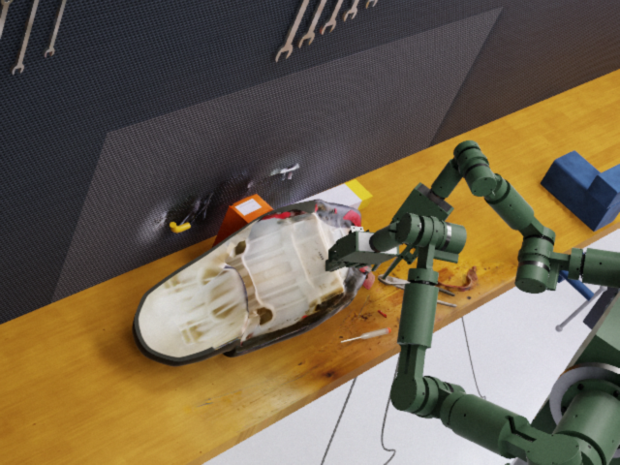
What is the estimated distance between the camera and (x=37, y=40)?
6.929ft

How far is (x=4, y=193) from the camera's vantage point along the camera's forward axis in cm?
233.7

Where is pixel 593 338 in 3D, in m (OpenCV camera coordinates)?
(0.498, 0.186, 2.447)

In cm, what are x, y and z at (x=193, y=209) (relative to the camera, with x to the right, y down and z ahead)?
(-24.0, -4.7, 286.2)

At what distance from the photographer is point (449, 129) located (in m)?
3.550

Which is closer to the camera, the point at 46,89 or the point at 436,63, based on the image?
the point at 46,89

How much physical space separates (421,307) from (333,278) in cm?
38.8

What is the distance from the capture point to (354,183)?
3264 millimetres

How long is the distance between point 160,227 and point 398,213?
0.513m

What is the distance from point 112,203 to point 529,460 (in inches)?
35.94

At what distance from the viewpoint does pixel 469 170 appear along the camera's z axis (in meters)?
2.803

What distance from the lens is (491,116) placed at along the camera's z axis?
12.129 ft

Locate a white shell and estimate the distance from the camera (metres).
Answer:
(272, 300), 2.779 metres

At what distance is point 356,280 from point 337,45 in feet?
1.642

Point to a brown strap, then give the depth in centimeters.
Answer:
[472, 272], 321.6 centimeters

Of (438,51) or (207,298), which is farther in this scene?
(438,51)

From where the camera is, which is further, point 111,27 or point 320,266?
point 320,266

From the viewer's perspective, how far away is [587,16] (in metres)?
3.680

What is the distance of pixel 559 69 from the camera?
3808 millimetres
